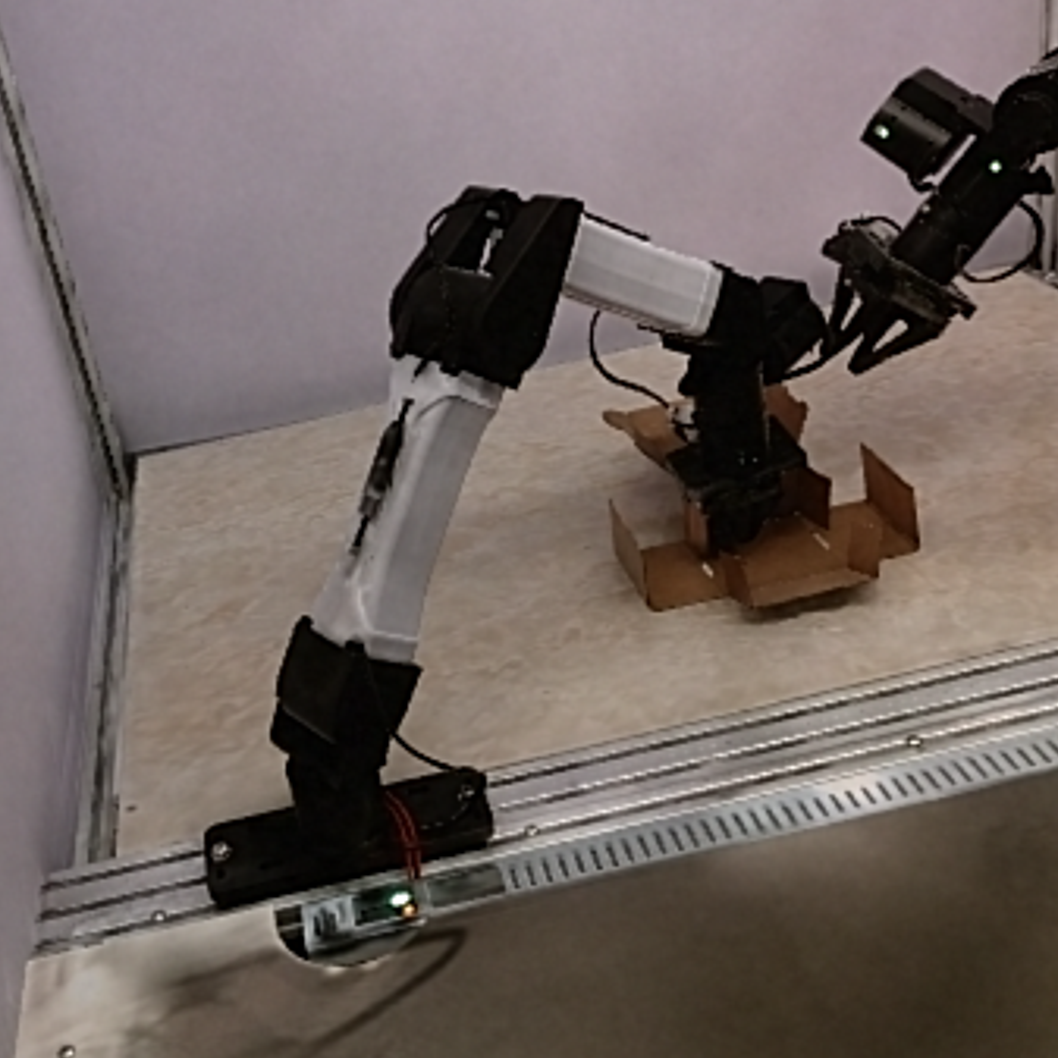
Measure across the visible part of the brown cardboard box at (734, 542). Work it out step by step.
Actual size ≈ 25.1 cm
Endpoints: (623, 568), (916, 502)
Size in the image = sqrt((916 - 623)^2 + (568 - 502)^2) = 300 px
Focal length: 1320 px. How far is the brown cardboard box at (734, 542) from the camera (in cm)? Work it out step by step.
Distance from the camera = focal length * actual size / size in the image = 1320 * 25.1 / 300 = 110.4 cm
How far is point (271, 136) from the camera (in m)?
1.503
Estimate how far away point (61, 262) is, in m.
1.495
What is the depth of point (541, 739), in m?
0.994
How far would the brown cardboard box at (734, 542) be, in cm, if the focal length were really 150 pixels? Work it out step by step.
Distance from the camera = focal length * actual size / size in the image = 150 * 25.1 / 300 = 12.6 cm
